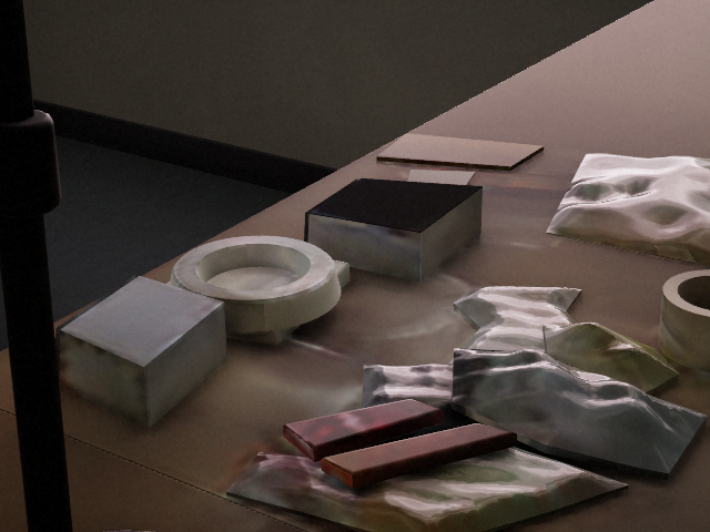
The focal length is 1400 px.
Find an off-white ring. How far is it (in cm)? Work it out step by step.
Position in the image: (290, 288)
Edge pixels: (171, 274), (339, 300)
Size in pixels = sqrt((339 - 171)**2 + (300 - 274)**2) = 170 px
True size ~ 11.3 cm
Distance from the camera = focal length * true size / size in pixels = 1400 * 11.3 / 170 = 93.1 cm
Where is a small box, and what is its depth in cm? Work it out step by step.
Position in the image: (159, 331)
Edge pixels: (81, 396), (198, 293)
Size in pixels = sqrt((198 - 81)**2 + (396 - 293)**2) = 156 px
True size ~ 9.7 cm
Distance from the camera = focal length * true size / size in pixels = 1400 * 9.7 / 156 = 87.1 cm
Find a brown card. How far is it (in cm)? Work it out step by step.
Position in the image: (511, 153)
Edge pixels: (389, 146), (531, 157)
Size in pixels = sqrt((531 - 389)**2 + (157 - 146)**2) = 142 px
True size ~ 12.5 cm
Distance from the camera = focal length * true size / size in pixels = 1400 * 12.5 / 142 = 123.2 cm
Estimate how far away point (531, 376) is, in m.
0.804
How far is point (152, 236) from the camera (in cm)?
300.7
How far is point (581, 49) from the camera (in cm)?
154.1
